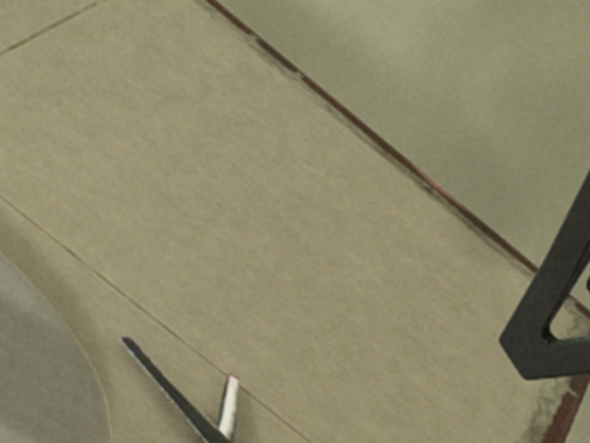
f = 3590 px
1. How far off is the spot at column 44, row 198 from whoever took this picture? [m] Use a full sentence.
The estimated depth of the spot at column 44, row 198 from the camera is 1.3 meters.
2. Tell me the distance from the viewpoint to the spot at column 93, row 79. [m] Use a full sentence.
Along the camera's viewing axis, the spot at column 93, row 79 is 1.4 meters out.
3. The spot at column 102, row 132 and the spot at column 447, row 2: which one is nearer to the camera? Use a full sentence.
Looking at the spot at column 102, row 132 and the spot at column 447, row 2, the camera sits closer to the spot at column 102, row 132.
4. If I drew a straight line from the spot at column 102, row 132 to the spot at column 513, row 88, how long would it be? [m] Use a full sentence.
The distance of the spot at column 102, row 132 from the spot at column 513, row 88 is about 1.6 meters.
5. How far would I have to move to get from the spot at column 44, row 198 to the spot at column 154, row 21 in a straight line? [m] Use a full sentence.
The actual distance between the spot at column 44, row 198 and the spot at column 154, row 21 is close to 0.2 meters.
6. Is the spot at column 513, row 88 in front of the spot at column 279, row 422, as seen from the camera?
no
7. Estimate the real-world distance between the spot at column 93, row 79 and the spot at column 447, row 2. [m] Use a full sentence.
The estimated distance from the spot at column 447, row 2 to the spot at column 93, row 79 is 1.6 meters.
